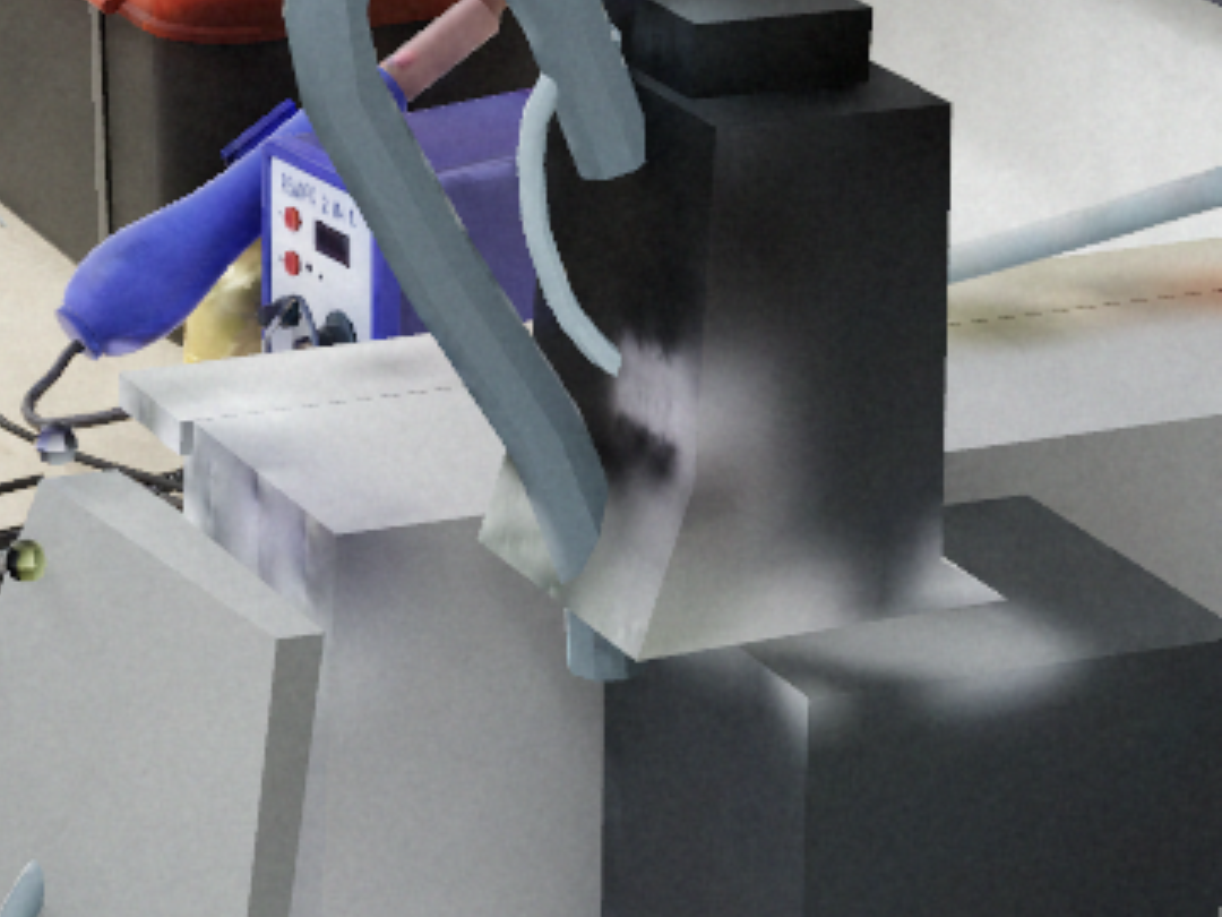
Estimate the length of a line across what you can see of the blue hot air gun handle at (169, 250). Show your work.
Physical size ≈ 4.4 cm
Endpoints: (147, 217), (203, 300)
Size in pixels = √((203 − 147)² + (300 − 217)²) = 100 px
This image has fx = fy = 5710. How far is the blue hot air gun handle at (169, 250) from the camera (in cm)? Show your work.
Depth = focal length × physical size / size in pixels = 5710 × 4.4 / 100 = 251.2 cm
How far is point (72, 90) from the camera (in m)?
2.68
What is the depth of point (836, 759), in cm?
129.5
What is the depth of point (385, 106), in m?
1.22
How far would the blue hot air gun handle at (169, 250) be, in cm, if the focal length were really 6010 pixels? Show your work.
Depth = focal length × physical size / size in pixels = 6010 × 4.4 / 100 = 264.4 cm
